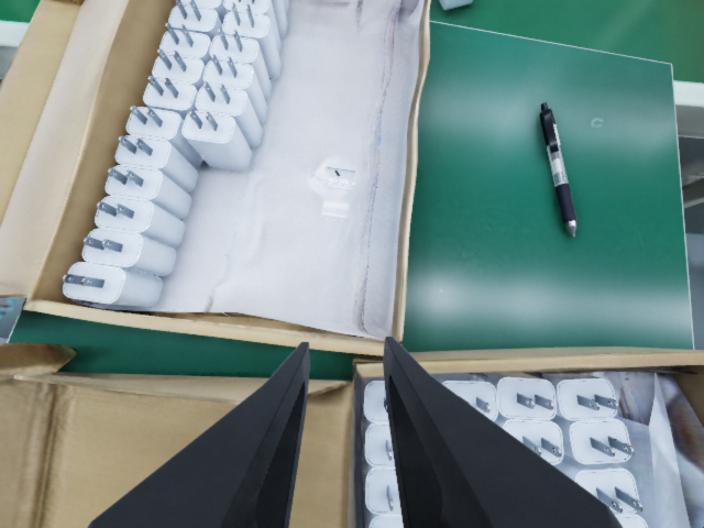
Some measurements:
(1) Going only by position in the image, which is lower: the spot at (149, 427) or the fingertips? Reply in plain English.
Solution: The spot at (149, 427) is lower in the image.
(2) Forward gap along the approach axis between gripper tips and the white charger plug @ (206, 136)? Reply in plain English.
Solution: Along where the gripper points, the separation between its tips and the white charger plug @ (206, 136) is 16.2 cm.
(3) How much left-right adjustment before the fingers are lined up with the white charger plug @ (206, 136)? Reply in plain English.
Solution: The horizontal offset in the image from the tool tip to the white charger plug @ (206, 136) is 11.4 cm to the left.
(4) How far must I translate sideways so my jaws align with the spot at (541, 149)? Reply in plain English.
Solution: The lateral shift required before the jaws line up with the spot at (541, 149) is 20.5 cm to the right.
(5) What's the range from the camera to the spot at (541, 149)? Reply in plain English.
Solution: The spot at (541, 149) appears at a camera distance of 28.5 cm.
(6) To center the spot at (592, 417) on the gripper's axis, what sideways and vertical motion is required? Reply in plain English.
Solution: The sideways and vertical offset from the gripper's axis to the spot at (592, 417) is 17.0 cm to the right and 9.7 cm down.
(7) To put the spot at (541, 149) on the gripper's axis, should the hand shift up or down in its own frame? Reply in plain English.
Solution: For pointing at the spot at (541, 149), the required vertical shift in the end effector's frame is up.
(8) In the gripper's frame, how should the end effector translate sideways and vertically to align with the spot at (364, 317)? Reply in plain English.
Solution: The alignment correction needed for the spot at (364, 317) in the end effector's frame is 1.5 cm to the right and 6.5 cm down.
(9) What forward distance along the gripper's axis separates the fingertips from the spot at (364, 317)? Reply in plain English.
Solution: The spot at (364, 317) lies ahead of the gripper tips, along the gripper axis, by 10.9 cm.
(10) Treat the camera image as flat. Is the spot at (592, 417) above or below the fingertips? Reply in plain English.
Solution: The spot at (592, 417) appears below the fingertips in the camera image.
